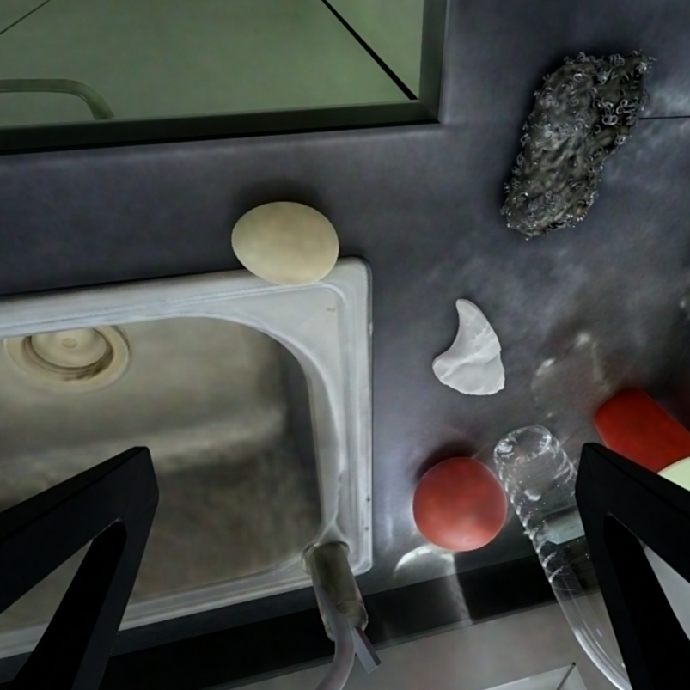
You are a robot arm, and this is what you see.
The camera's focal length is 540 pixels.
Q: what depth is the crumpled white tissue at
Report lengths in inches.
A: 15.4 inches
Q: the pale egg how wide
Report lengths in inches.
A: 2.1 inches
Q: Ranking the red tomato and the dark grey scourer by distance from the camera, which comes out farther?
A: the red tomato
